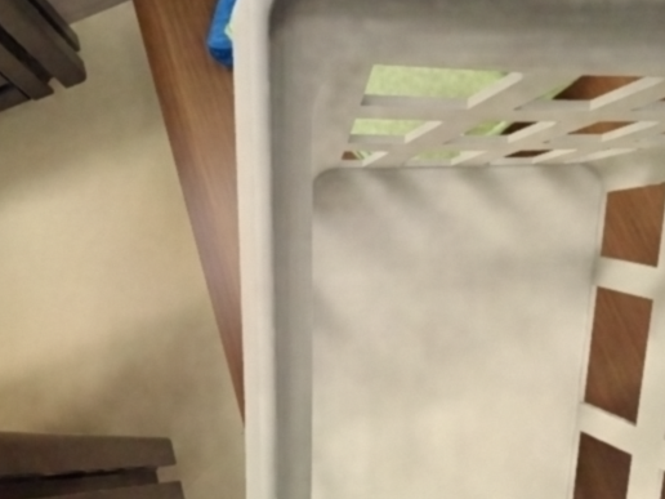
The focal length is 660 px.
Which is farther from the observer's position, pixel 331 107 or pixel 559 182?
pixel 559 182

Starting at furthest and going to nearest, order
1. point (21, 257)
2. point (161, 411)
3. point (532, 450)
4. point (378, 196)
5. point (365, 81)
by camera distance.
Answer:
point (21, 257), point (161, 411), point (532, 450), point (378, 196), point (365, 81)

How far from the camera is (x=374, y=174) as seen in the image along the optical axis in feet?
0.38

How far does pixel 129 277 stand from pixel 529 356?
11.59 inches

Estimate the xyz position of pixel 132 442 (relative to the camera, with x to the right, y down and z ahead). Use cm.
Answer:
(-9.4, 9.0, 30.3)

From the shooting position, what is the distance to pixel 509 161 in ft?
0.40

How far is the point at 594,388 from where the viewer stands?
0.20 m

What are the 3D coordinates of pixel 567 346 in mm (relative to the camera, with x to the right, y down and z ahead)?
(48, 20, 136)

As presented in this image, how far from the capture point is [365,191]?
0.381 feet

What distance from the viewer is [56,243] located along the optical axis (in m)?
0.40

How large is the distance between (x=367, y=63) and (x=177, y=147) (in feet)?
0.66

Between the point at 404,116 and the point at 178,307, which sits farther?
the point at 178,307

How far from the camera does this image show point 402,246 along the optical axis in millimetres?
120

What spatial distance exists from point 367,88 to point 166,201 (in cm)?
21.2

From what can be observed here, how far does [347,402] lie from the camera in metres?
0.12

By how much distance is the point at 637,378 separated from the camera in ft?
0.67

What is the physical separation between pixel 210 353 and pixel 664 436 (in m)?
0.27
